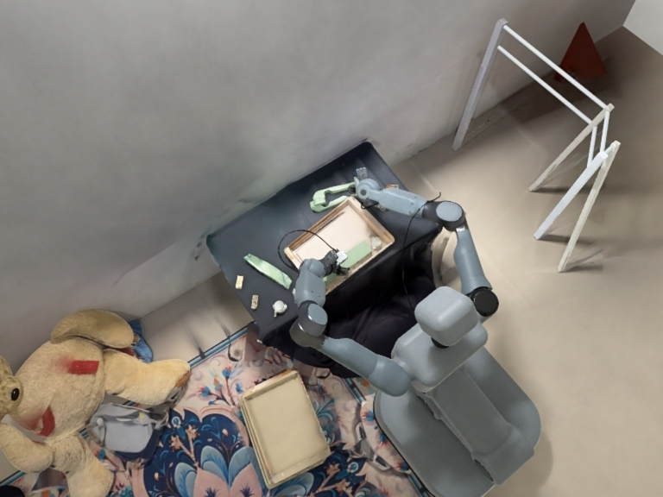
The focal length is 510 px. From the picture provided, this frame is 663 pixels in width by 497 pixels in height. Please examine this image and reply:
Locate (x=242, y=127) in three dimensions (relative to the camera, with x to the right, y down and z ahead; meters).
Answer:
(-0.334, -0.453, 1.894)

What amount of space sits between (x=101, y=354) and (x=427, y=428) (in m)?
1.456

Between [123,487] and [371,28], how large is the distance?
2219mm

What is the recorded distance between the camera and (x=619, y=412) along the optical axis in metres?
2.374

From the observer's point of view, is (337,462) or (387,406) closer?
(387,406)

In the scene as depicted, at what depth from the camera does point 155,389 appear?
2.292m

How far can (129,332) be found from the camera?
230.6cm

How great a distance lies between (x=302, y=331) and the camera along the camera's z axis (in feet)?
5.304

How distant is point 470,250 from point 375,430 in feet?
3.368

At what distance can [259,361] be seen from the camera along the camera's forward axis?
8.166 ft

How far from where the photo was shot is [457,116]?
290.4cm

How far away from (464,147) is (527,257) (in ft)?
2.404

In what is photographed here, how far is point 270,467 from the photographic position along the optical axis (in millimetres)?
2226

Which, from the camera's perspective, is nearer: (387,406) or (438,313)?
(438,313)

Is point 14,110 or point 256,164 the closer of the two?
point 14,110

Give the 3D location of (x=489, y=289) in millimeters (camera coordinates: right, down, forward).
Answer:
(570, 148, 1827)

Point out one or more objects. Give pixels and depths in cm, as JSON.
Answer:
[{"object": "white stand", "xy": [496, 36], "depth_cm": 226.6}, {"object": "plush teddy bear", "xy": [66, 381], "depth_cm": 208.5}, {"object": "long green strip", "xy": [259, 264], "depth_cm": 224.0}, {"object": "grey bag", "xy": [135, 425], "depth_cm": 229.2}, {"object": "tray", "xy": [280, 424], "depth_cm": 229.7}]

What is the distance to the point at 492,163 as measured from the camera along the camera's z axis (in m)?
2.898
